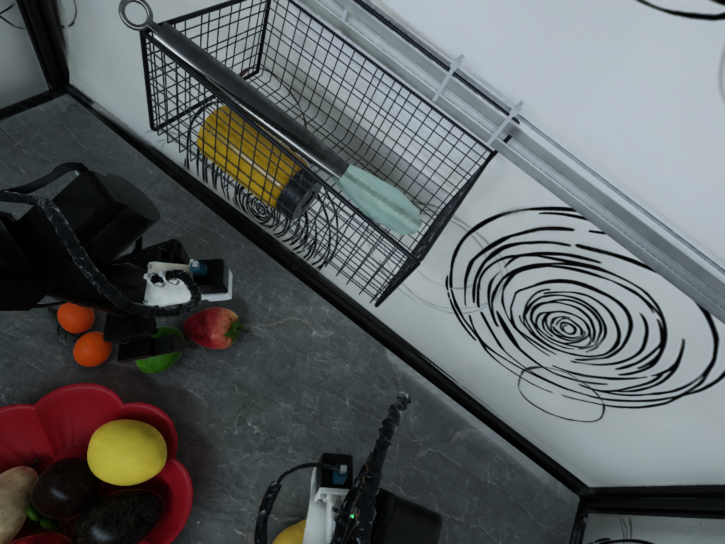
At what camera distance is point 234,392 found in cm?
56.6

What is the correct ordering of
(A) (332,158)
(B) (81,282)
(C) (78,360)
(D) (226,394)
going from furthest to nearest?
1. (D) (226,394)
2. (C) (78,360)
3. (B) (81,282)
4. (A) (332,158)

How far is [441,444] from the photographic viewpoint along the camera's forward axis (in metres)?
0.632

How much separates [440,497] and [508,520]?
0.387ft

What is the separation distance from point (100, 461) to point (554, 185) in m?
0.520

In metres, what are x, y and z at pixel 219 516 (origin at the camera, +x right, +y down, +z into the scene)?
(-0.175, 0.299, 0.494)

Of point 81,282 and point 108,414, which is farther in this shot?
point 108,414

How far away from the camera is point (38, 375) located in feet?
1.636

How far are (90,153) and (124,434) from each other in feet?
1.550

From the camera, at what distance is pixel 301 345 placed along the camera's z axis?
0.631 m

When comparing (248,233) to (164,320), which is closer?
(164,320)

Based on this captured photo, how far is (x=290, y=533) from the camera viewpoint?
476mm

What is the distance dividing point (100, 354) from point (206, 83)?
386 millimetres

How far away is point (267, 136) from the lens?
0.948 feet

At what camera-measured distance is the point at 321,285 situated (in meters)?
0.715

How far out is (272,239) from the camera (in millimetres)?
722

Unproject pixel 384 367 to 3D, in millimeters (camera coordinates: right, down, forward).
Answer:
(35, 155, 660)

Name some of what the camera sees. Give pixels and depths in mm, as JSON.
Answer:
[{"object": "dark purple mangosteen", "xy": [68, 491], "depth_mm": 407}, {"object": "small orange fruit", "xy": [72, 317], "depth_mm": 505}, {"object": "black wire basket", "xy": [412, 258], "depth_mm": 289}, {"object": "yellow lemon", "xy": [138, 448], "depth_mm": 425}]
